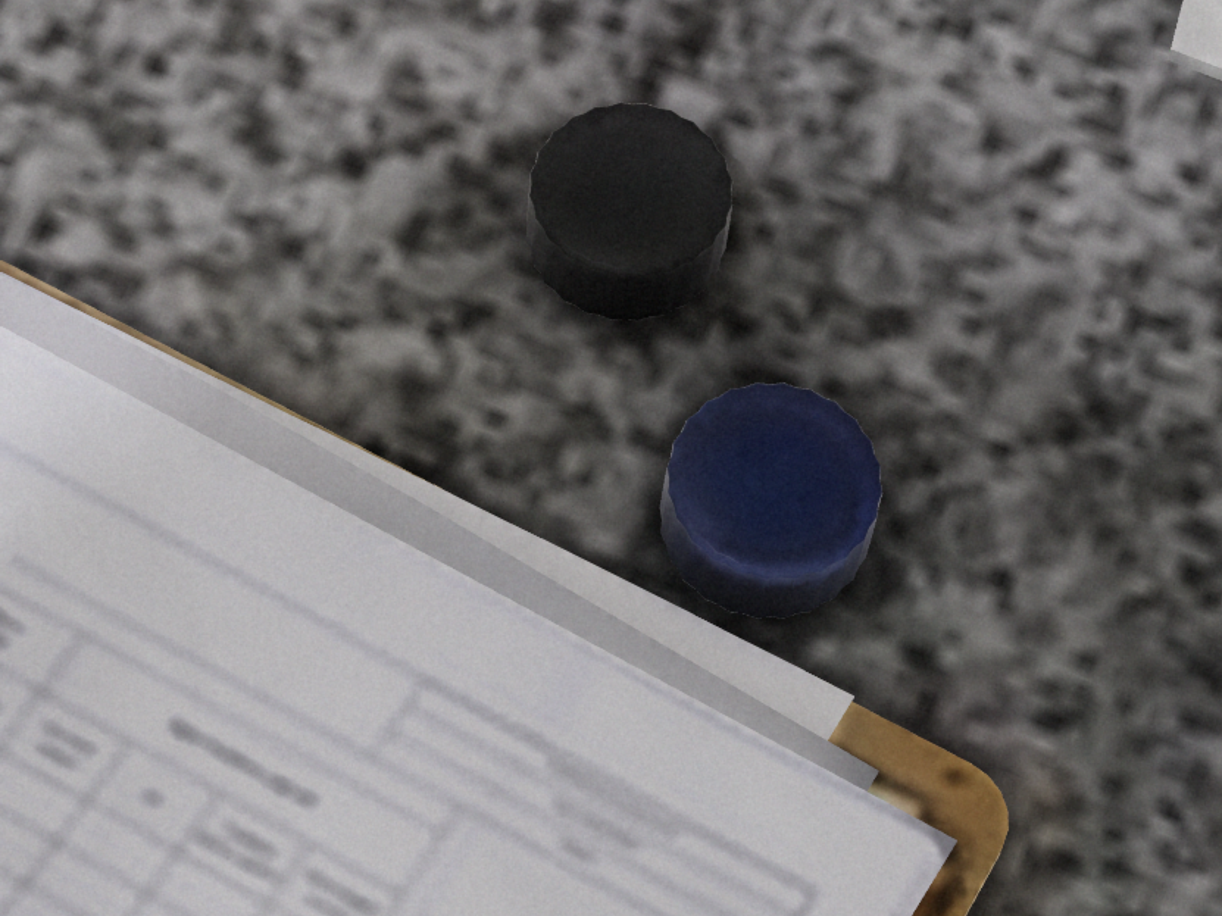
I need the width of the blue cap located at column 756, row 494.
It's about 2.6 cm across.
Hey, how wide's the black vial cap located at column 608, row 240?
I'd say 2.5 cm.
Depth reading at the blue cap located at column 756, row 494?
I'd say 51.6 cm.
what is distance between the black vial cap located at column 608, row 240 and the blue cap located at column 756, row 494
They're about 3.8 cm apart.
